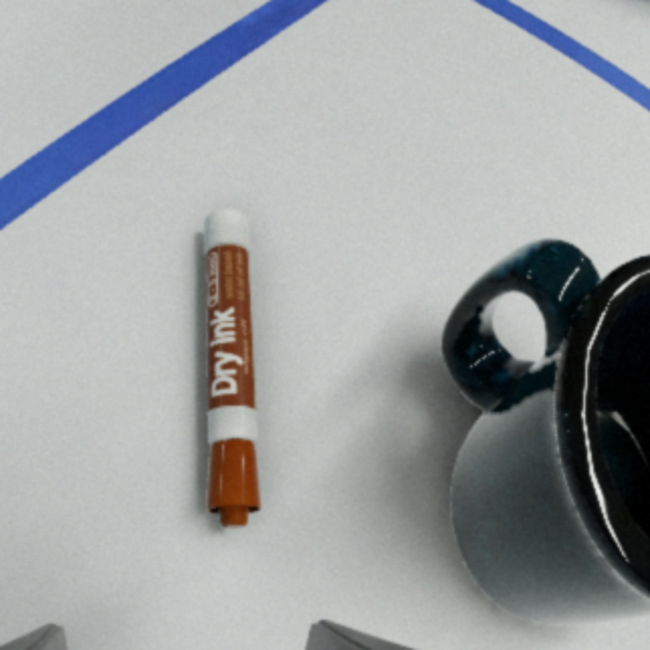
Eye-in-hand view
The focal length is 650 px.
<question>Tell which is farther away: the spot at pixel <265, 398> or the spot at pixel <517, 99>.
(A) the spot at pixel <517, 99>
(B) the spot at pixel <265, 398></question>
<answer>A</answer>
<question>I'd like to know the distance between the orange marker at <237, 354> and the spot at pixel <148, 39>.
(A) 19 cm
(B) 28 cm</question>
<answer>A</answer>
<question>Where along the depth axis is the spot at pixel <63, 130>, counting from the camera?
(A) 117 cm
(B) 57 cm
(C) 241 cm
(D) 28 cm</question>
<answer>D</answer>
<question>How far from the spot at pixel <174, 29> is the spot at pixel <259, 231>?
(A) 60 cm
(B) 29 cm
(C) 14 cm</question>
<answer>C</answer>
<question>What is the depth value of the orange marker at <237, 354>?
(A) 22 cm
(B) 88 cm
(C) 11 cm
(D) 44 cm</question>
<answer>A</answer>
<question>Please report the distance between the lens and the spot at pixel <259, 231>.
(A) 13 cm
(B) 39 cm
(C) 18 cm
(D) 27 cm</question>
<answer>D</answer>
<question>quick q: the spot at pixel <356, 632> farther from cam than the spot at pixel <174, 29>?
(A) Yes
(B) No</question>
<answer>B</answer>
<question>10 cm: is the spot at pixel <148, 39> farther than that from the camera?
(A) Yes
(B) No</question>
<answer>A</answer>
